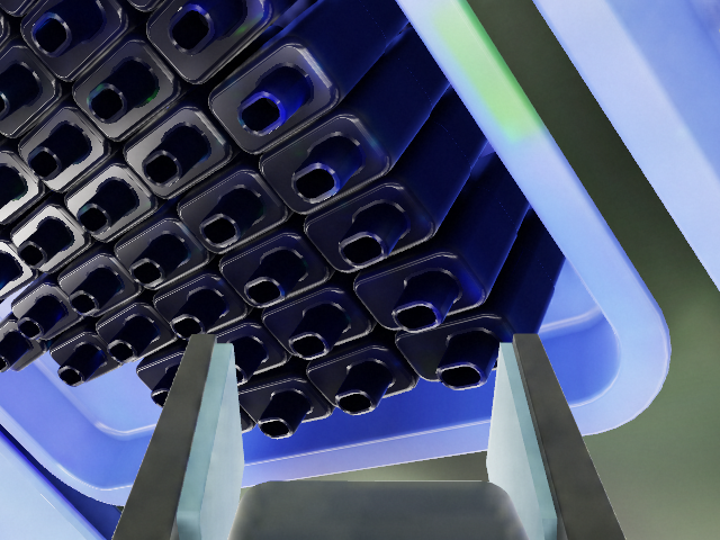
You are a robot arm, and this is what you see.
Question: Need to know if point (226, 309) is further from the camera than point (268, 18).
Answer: yes

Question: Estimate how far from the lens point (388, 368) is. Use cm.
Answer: 28.9cm

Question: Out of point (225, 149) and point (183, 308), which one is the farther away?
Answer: point (183, 308)

